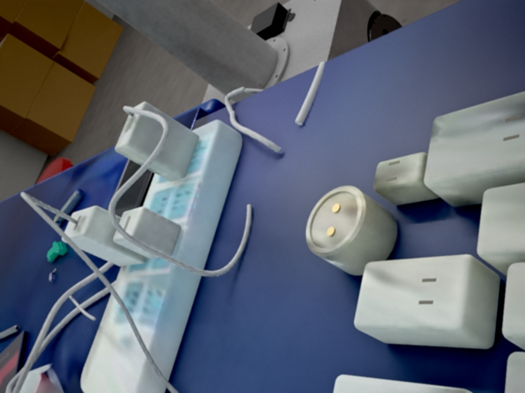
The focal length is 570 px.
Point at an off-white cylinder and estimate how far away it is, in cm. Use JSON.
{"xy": [345, 211], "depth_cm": 30.1}
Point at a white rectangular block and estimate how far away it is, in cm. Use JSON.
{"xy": [442, 295], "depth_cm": 23.5}
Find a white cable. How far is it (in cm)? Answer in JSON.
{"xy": [42, 345], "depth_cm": 58.0}
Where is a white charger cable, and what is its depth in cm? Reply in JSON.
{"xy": [43, 215], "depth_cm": 37.0}
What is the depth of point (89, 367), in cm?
45.1
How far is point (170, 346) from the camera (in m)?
0.408
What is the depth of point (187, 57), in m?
1.392
